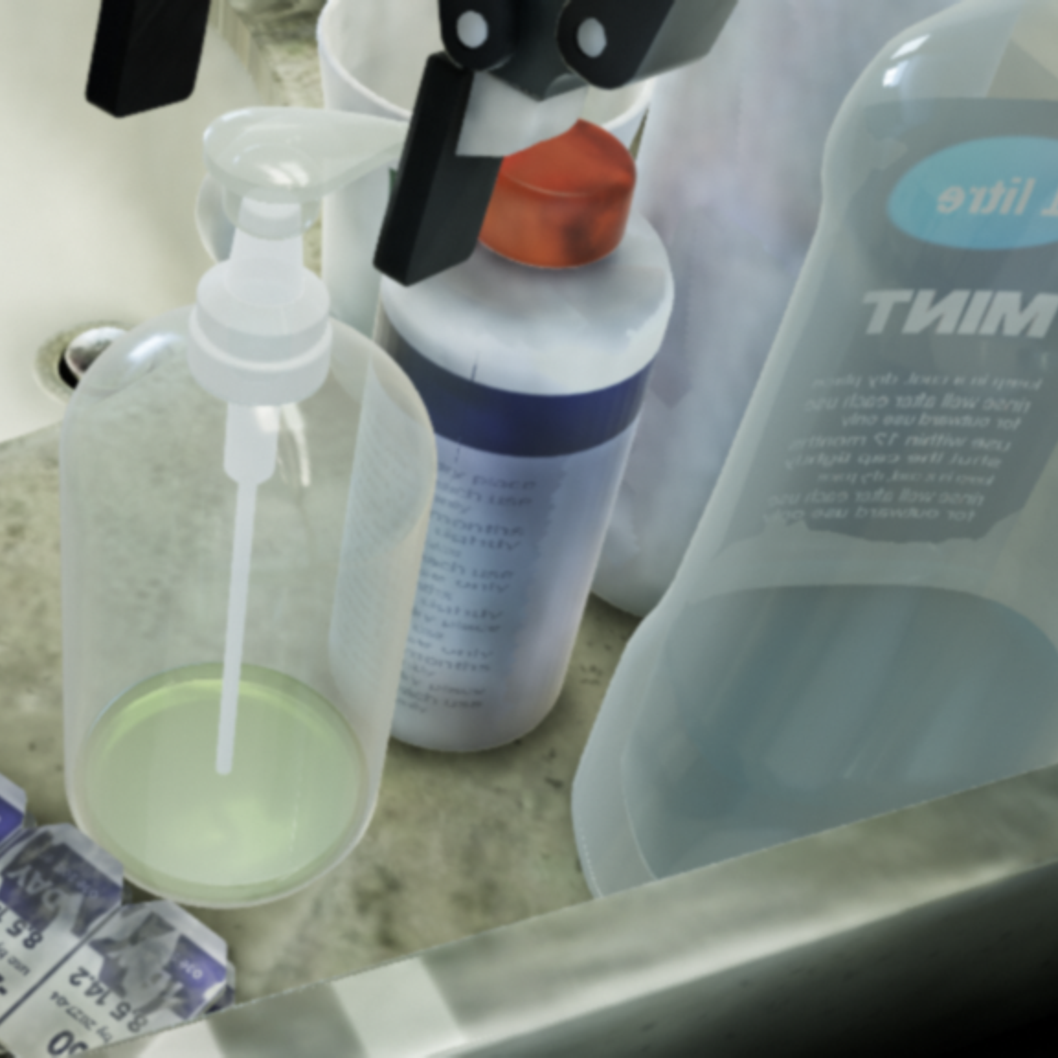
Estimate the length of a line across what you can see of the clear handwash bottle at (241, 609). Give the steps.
Real size ~ 6.9 cm
Edges: (60, 592), (409, 625)
Size in the image = sqrt((409 - 60)**2 + (625 - 592)**2) = 351 px
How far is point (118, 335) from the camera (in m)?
0.758
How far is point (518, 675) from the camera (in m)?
0.416
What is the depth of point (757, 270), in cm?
39.2
